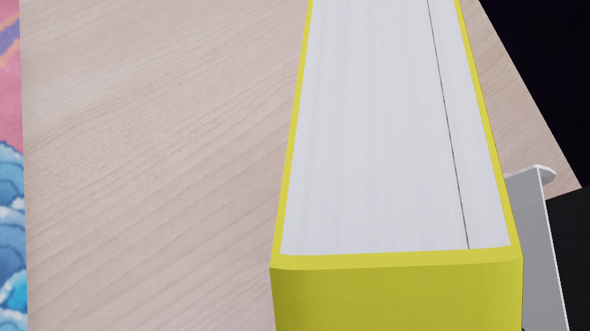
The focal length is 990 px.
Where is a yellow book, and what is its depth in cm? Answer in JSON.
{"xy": [414, 128], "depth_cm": 7.1}
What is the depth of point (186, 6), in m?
0.528
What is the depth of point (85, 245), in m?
0.438
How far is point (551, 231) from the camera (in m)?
0.404
